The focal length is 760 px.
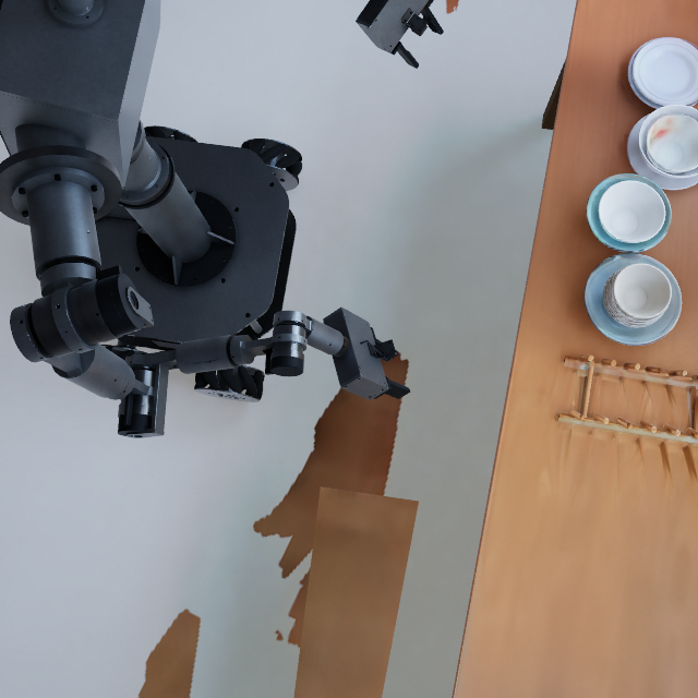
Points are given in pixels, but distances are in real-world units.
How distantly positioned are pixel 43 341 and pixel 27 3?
0.433m

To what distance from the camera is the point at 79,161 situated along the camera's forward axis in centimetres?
99.1

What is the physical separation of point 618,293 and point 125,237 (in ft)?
3.941

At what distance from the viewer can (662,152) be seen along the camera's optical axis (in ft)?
4.719

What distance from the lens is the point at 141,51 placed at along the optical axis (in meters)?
1.078

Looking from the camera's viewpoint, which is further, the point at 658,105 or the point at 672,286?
the point at 658,105

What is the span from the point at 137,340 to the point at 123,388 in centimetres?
90.3

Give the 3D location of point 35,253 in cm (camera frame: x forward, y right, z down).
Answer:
(97.7, -40.1, -12.2)

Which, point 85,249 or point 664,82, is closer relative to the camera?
point 85,249

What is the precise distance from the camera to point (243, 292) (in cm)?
188.0

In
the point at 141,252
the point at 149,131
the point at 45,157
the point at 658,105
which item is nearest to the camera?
the point at 45,157

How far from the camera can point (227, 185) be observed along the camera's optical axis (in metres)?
1.938

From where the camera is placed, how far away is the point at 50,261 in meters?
0.961

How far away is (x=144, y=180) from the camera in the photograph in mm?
1474

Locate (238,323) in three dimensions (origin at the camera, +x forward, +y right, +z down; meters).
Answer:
(1.865, -0.270, -0.062)

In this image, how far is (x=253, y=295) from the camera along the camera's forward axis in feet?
6.159

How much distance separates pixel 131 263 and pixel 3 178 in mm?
931

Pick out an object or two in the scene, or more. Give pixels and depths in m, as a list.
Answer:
- small white bowl (642, 286): 1.345 m
- wooden plate rack (657, 372): 1.298 m
